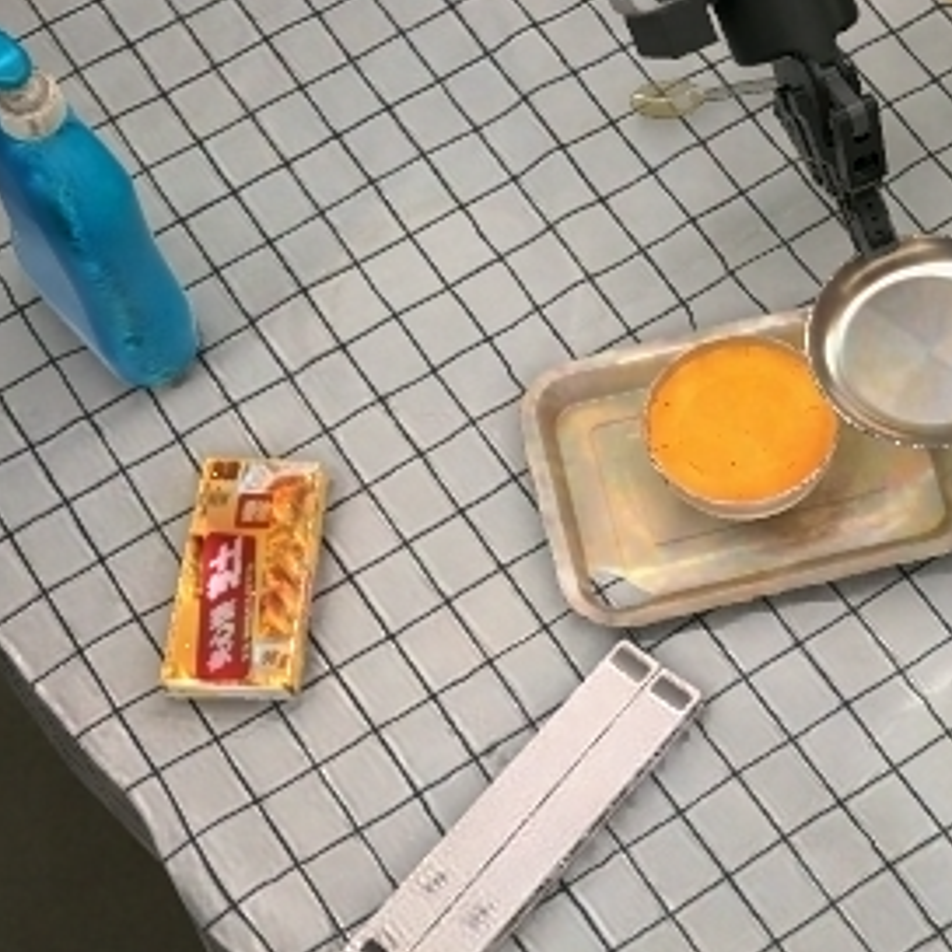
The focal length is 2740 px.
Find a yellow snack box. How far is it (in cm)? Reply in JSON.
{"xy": [271, 537], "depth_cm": 161.1}
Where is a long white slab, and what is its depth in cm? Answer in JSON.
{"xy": [502, 845], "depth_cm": 151.6}
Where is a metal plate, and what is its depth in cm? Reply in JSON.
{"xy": [904, 337], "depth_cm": 153.8}
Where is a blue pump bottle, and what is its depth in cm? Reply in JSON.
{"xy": [78, 176], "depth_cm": 151.7}
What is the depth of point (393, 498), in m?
1.647
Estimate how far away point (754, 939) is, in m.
1.508
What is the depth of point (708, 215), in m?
1.742
